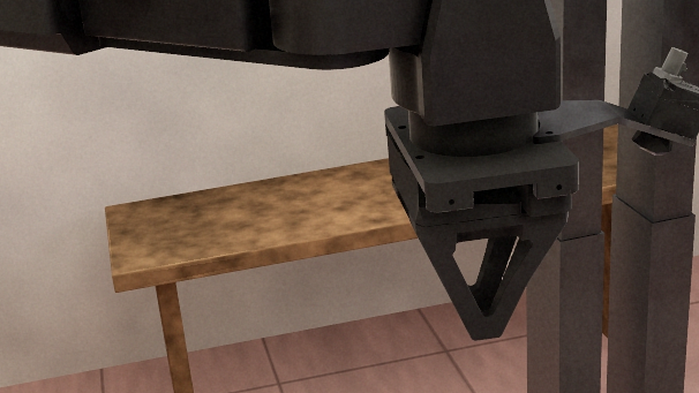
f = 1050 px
Q: How far away does pixel [554, 7] sit from the point where this was shot?
A: The estimated depth of pixel [554, 7] from the camera is 0.94 meters.
Q: Compute the depth difference, pixel [272, 85] minus pixel [423, 100].
A: Relative to pixel [423, 100], pixel [272, 85] is further back by 1.91 meters.
Q: Depth comparison between pixel [330, 219] and pixel [689, 115]: which is farther?
A: For pixel [330, 219] versus pixel [689, 115], the deeper object is pixel [330, 219].
Q: distance from camera to pixel [10, 99]?
A: The z-distance from the camera to pixel [10, 99] is 2.20 meters.
Q: Need depth of pixel [113, 173] from the camera.
A: Pixel [113, 173] lies at roughly 2.32 meters from the camera.
Q: From pixel [10, 99], how far is pixel [272, 85]?
A: The distance from pixel [10, 99] to pixel [272, 85] is 0.57 meters.
